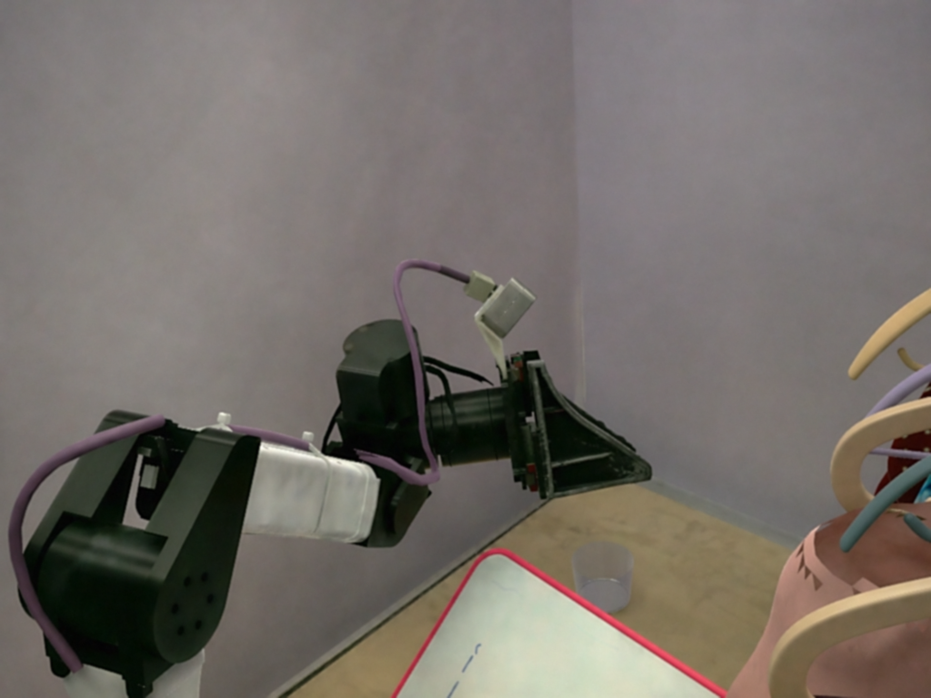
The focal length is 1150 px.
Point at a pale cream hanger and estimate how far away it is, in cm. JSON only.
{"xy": [887, 337], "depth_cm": 74.9}
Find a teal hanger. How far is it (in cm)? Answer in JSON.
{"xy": [872, 508], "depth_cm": 58.0}
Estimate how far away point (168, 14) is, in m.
0.850
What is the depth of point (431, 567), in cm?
126.0
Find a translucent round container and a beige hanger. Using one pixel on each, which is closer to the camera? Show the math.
Translucent round container: pixel (589, 563), depth ≈ 116.7 cm
Beige hanger: pixel (795, 649), depth ≈ 48.5 cm
Compare the depths: 48.5 < 116.7
Closer: beige hanger
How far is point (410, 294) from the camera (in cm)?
111.7
